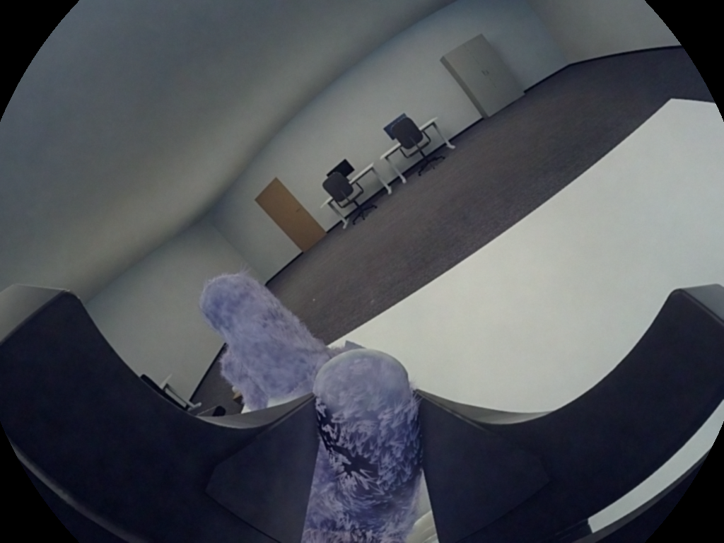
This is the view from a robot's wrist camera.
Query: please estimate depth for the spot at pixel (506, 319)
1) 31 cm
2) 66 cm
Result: 1
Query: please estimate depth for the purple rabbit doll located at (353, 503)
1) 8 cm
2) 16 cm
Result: 1
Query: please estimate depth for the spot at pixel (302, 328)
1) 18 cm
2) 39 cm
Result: 1
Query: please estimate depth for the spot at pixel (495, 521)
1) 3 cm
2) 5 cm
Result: 1
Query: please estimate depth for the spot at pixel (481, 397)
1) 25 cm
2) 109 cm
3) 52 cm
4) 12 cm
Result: 1
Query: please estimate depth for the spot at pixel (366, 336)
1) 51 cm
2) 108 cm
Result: 1
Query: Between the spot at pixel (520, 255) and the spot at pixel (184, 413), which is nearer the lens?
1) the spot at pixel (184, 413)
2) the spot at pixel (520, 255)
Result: 1
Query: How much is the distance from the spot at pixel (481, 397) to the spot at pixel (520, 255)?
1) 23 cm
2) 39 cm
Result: 1
